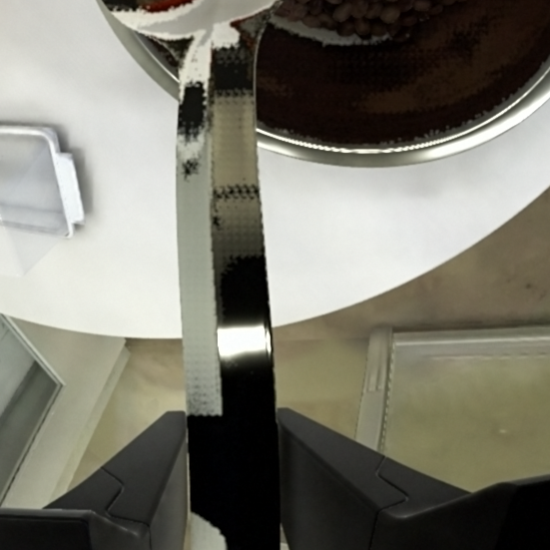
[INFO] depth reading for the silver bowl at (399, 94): 0.229 meters.
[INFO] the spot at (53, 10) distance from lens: 0.266 meters.
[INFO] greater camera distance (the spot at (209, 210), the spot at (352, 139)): The spot at (352, 139).
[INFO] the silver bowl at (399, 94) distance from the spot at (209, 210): 0.172 meters.
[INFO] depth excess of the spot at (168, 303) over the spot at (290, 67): 0.200 meters.
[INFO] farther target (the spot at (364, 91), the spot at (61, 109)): The spot at (61, 109).
